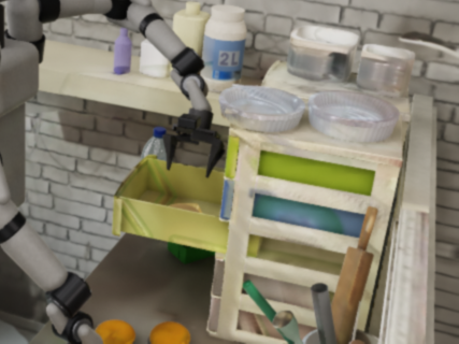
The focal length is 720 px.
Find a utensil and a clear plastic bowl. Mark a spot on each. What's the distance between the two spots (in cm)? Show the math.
Utensil: pixel (289, 325), depth ~ 122.0 cm
Clear plastic bowl: pixel (273, 105), depth ~ 152.3 cm
Difference in the image plane ~ 38.4 cm
Depth difference = 152.3 - 122.0 = 30.3 cm
Straight-line distance = sqrt(difference in the image plane**2 + depth difference**2) = sqrt(38.4**2 + 30.3**2) = 48.9 cm
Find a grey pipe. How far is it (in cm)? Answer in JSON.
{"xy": [317, 297], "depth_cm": 118.5}
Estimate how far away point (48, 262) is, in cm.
123.4
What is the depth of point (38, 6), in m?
1.630
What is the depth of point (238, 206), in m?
1.479
